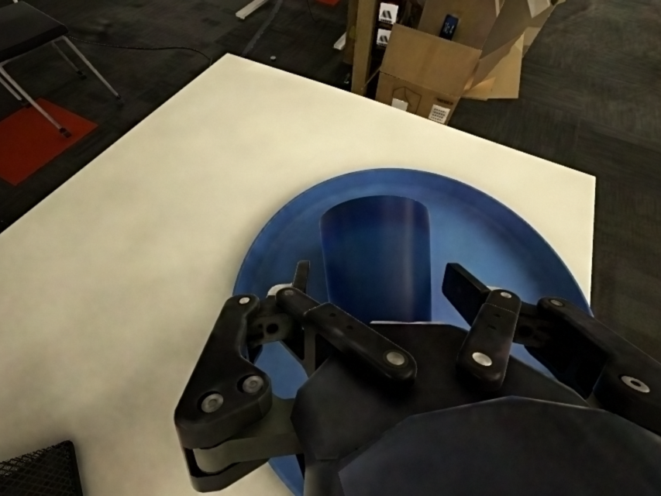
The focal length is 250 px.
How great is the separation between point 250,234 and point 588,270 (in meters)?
0.288

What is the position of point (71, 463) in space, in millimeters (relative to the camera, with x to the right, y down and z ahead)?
(-151, 126, 146)

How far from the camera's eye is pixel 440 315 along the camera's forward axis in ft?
0.614

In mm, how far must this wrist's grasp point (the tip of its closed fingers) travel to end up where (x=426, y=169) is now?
140

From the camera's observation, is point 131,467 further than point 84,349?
No

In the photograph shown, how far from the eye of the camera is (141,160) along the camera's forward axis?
252 mm

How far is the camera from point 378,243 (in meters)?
0.135

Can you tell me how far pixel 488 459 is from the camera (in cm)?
3.3

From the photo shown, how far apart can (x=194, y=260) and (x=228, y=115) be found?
7.02 inches

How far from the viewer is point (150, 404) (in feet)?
0.533

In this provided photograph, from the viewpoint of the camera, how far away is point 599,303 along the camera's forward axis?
128.3 cm

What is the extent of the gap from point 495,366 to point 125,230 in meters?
0.273

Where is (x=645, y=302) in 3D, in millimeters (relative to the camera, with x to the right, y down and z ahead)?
(1618, 279, 1291)

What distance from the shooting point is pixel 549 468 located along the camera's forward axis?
0.031m

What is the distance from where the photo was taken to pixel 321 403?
66 mm

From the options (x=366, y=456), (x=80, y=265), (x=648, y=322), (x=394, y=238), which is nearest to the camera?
(x=366, y=456)

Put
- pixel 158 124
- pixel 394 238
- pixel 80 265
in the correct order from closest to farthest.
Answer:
pixel 394 238 → pixel 80 265 → pixel 158 124

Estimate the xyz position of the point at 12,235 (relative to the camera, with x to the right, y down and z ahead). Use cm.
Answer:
(-27.1, -1.1, 21.2)

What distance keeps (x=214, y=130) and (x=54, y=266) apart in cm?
18.6

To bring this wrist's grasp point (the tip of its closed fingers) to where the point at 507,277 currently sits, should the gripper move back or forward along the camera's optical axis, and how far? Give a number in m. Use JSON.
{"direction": "forward", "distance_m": 0.028}

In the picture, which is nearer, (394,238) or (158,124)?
(394,238)

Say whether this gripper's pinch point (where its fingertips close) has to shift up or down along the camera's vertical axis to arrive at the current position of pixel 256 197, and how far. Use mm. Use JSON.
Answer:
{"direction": "up", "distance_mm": 60}

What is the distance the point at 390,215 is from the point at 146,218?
0.704 ft

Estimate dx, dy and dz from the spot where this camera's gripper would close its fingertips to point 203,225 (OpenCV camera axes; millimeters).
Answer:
(-142, -33, 48)

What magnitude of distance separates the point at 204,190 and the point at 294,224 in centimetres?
9.7

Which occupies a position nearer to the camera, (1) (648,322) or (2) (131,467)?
(2) (131,467)

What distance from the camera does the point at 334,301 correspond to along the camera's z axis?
0.145 m
